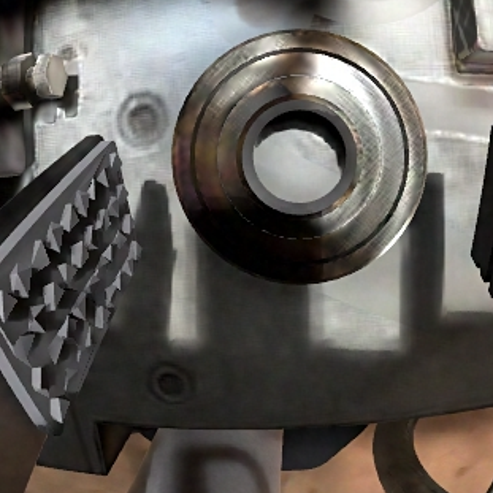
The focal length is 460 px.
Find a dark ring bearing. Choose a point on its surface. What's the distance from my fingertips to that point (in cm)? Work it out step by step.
Where the fingertips would meet: pixel (308, 197), depth ≈ 7.2 cm
Dark ring bearing: pixel (325, 68), depth ≈ 8.6 cm
Ahead = object depth − fingertip depth = 8.6 − 7.2 = 1.4 cm
Right of the fingertips ≈ 0.3 cm
Down from the fingertips ≈ -2.5 cm
Total distance = √(ahead² + right² + down²) = √(1.4² + 0.3² + (-2.5)²) = 2.9 cm
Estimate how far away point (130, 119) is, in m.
0.106
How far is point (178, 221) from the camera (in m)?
0.109
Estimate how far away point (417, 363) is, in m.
0.114
